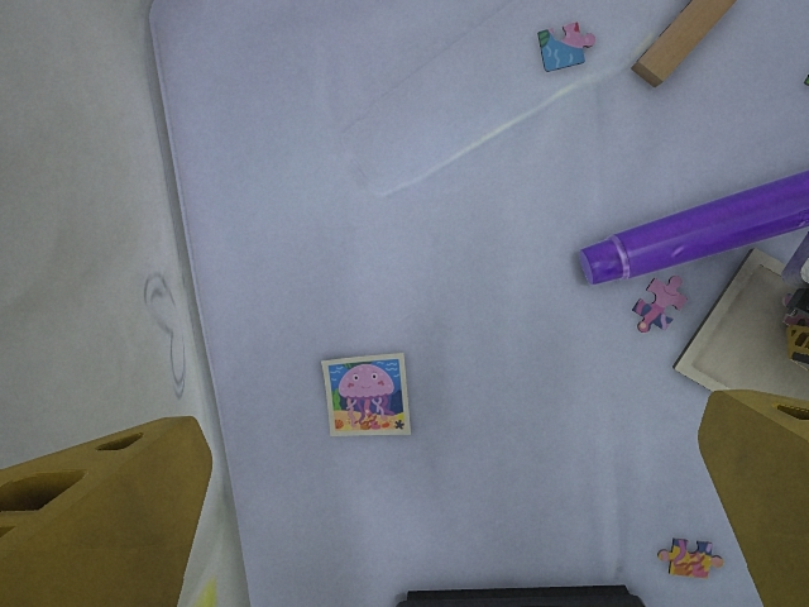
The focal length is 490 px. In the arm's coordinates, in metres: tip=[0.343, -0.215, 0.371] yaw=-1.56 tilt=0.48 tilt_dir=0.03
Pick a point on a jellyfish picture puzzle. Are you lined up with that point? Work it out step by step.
Jellyfish picture puzzle: pixel (377, 390)
Spot straight below the gripper: (443, 299)
Gap right in the image ≈ -0.060 m
Gap up in the image ≈ -0.070 m
Image right, in the arm's axes = (cos(yaw), sin(yaw)) = (cos(-1.56), sin(-1.56)) = (0.011, -1.000)
Image up, in the arm's axes = (-sin(yaw), cos(yaw)) = (1.000, 0.011)
Move = gap right × image right + gap up × image up = -0.060 × (0.011, -1.000) + (-0.070) × (1.000, 0.011) = (-0.071, 0.059) m
Goal = tip + move = (0.343, -0.215) + (-0.071, 0.059) = (0.272, -0.156) m
Length of the move = √((-0.071)² + 0.059²) = 0.092 m
Lined up (within 0.02 m)? 0.092 ≥ 0.02, so no
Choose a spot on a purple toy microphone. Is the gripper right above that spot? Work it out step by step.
Purple toy microphone: pixel (694, 232)
Spot straight below the gripper: (443, 299)
Gap right in the image ≈ 0.176 m
Gap up in the image ≈ 0.039 m
Image right, in the arm's axes = (cos(yaw), sin(yaw)) = (cos(-1.56), sin(-1.56)) = (0.011, -1.000)
Image up, in the arm's axes = (-sin(yaw), cos(yaw)) = (1.000, 0.011)
Move = gap right × image right + gap up × image up = 0.176 × (0.011, -1.000) + 0.039 × (1.000, 0.011) = (0.041, -0.176) m
Goal = tip + move = (0.343, -0.215) + (0.041, -0.176) = (0.384, -0.391) m
Length of the move = √(0.041² + (-0.176)²) = 0.181 m
Lined up (within 0.02 m)? 0.181 ≥ 0.02, so no
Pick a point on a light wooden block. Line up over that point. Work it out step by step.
Light wooden block: pixel (661, 65)
Spot straight below the gripper: (443, 299)
Gap right in the image ≈ 0.167 m
Gap up in the image ≈ 0.161 m
Image right, in the arm's axes = (cos(yaw), sin(yaw)) = (cos(-1.56), sin(-1.56)) = (0.011, -1.000)
Image up, in the arm's axes = (-sin(yaw), cos(yaw)) = (1.000, 0.011)
Move = gap right × image right + gap up × image up = 0.167 × (0.011, -1.000) + 0.161 × (1.000, 0.011) = (0.163, -0.165) m
Goal = tip + move = (0.343, -0.215) + (0.163, -0.165) = (0.506, -0.380) m
Length of the move = √(0.163² + (-0.165)²) = 0.232 m
Lined up already (within 0.02 m)? 0.232 ≥ 0.02, so no
